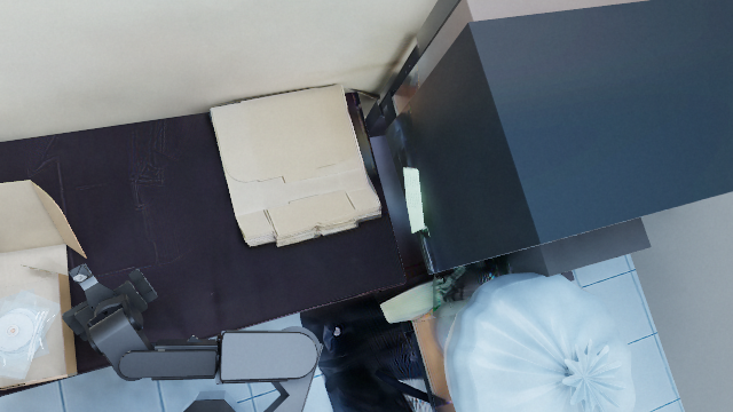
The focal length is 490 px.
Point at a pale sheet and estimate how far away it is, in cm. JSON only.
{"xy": [403, 298], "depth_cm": 154.4}
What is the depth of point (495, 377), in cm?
122.9
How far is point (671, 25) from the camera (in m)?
0.932
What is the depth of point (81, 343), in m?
1.060
